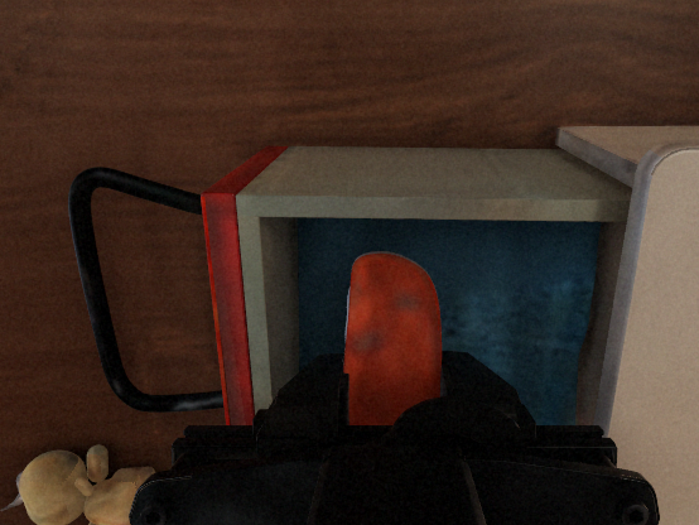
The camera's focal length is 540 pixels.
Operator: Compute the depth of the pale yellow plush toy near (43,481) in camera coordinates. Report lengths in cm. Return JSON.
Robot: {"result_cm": 26.9}
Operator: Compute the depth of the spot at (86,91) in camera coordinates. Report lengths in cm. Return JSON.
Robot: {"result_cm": 22.6}
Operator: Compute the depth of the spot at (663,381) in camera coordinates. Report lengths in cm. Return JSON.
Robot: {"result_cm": 13.9}
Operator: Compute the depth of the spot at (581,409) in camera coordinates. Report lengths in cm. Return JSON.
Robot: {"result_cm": 18.8}
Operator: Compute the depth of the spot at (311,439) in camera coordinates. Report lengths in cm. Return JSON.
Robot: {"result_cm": 11.7}
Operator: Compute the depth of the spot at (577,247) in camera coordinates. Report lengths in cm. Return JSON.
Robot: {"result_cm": 17.5}
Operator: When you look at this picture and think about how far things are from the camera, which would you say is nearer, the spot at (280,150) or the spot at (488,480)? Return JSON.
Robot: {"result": "spot at (488,480)"}
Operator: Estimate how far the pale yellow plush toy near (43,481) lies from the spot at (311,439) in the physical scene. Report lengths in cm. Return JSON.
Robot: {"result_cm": 21.6}
